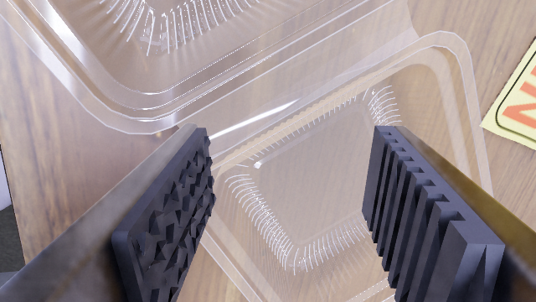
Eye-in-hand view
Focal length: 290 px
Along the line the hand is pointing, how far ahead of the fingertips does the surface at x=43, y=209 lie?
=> 0.045 metres
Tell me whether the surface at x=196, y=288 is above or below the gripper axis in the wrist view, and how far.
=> down: 0.126 metres
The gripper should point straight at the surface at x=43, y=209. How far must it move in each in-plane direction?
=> left: 0.119 metres; down: 0.051 metres
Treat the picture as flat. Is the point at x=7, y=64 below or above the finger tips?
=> above
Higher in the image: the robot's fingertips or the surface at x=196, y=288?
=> the robot's fingertips
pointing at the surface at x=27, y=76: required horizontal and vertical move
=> left: 0.108 metres; up: 0.012 metres
